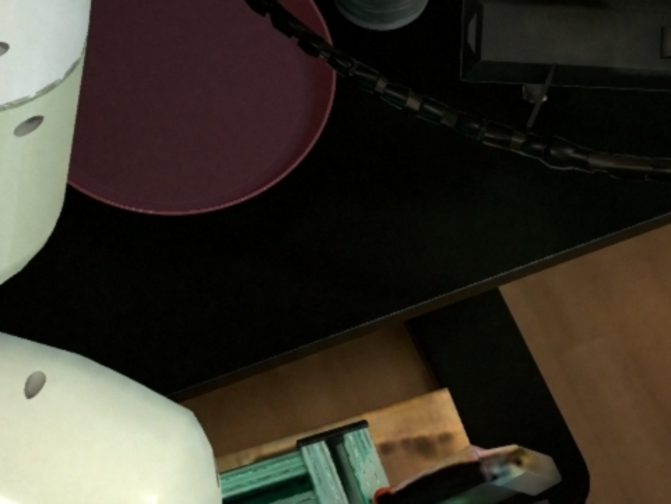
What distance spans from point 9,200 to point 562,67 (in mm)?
492

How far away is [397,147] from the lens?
1.54m

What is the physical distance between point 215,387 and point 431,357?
2.602 feet

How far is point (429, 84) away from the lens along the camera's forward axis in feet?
5.13

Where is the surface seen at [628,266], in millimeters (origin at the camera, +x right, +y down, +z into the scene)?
(254, 13, 2343)

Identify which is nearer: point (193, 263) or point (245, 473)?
point (245, 473)

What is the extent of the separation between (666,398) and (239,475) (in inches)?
39.18

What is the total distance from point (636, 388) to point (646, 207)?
0.77m

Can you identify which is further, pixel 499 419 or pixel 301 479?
pixel 499 419

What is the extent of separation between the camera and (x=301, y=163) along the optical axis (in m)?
1.53

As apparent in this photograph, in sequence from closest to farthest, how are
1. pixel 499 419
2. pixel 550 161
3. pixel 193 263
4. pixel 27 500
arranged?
pixel 27 500, pixel 550 161, pixel 193 263, pixel 499 419

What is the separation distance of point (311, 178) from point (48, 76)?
696mm

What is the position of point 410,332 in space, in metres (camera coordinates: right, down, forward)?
(0.063, 0.068, 2.287)

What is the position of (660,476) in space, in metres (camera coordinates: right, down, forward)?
(0.271, 0.187, 2.256)

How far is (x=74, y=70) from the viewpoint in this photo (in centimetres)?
85.6

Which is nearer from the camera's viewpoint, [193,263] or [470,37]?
[470,37]

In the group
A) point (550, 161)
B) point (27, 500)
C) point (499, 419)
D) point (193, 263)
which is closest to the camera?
point (27, 500)

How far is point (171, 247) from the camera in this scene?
150.6cm

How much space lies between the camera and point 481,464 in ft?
4.32

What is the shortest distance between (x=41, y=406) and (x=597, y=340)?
1410mm

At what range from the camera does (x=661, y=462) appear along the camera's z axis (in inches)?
89.04

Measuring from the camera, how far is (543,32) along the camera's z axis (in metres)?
1.29

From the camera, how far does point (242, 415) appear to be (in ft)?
7.41
